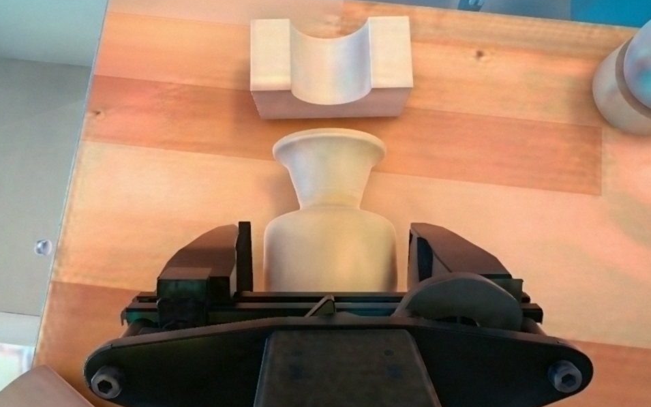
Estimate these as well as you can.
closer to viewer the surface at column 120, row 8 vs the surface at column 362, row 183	the surface at column 362, row 183
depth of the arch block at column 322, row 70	187mm
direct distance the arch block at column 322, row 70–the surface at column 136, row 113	83mm
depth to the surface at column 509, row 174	195mm
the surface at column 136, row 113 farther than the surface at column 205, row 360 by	108mm
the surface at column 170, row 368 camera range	91mm
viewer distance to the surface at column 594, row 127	199mm
